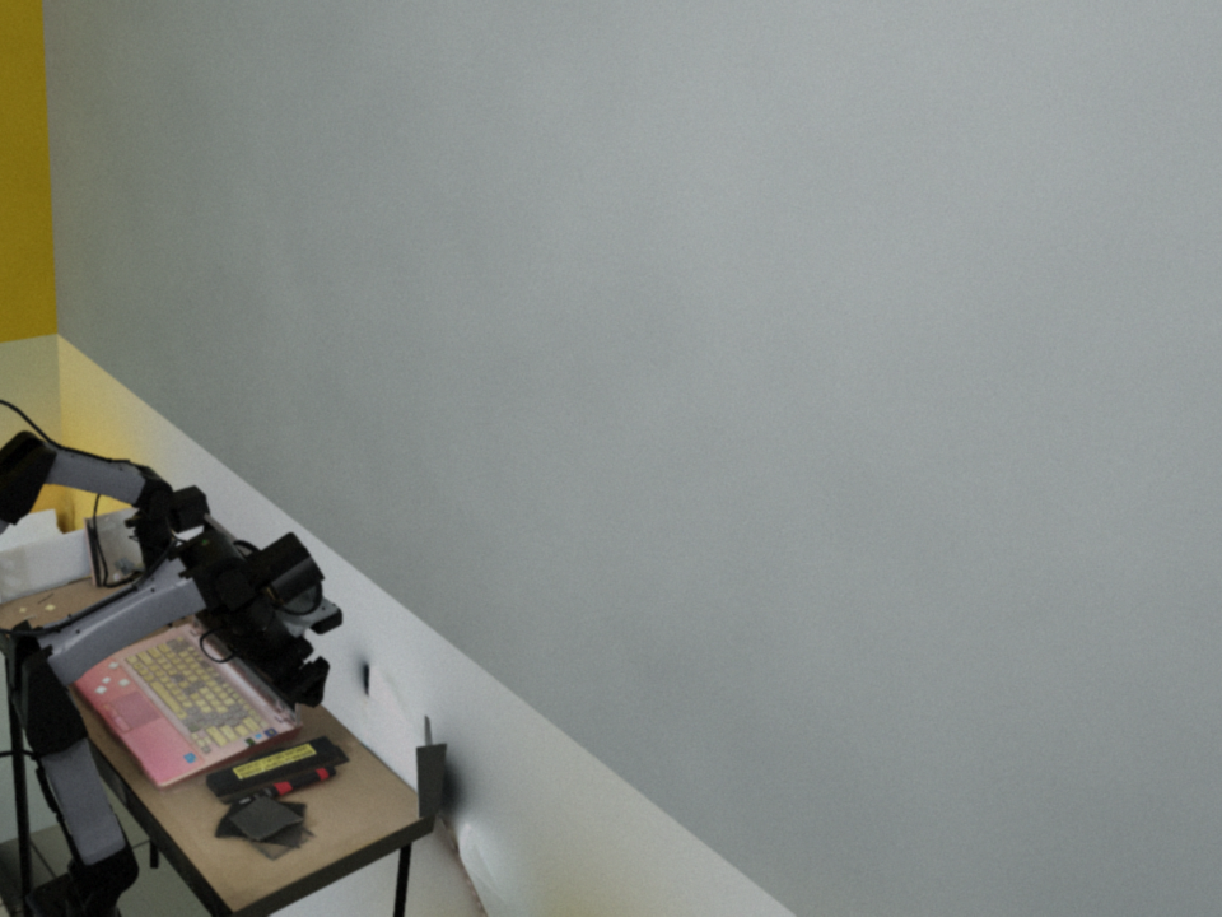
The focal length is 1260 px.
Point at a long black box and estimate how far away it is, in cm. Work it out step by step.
Position in the image: (316, 753)
Opposite edges: (208, 787), (334, 745)
Apparent size = √((334 - 208)² + (787 - 745)²) = 133 px
Real size ≈ 20.8 cm
Distance from the camera = focal length × real size / apparent size = 1260 × 20.8 / 133 = 197.1 cm
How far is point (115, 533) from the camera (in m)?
2.365
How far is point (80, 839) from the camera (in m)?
1.528
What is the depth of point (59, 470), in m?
2.003
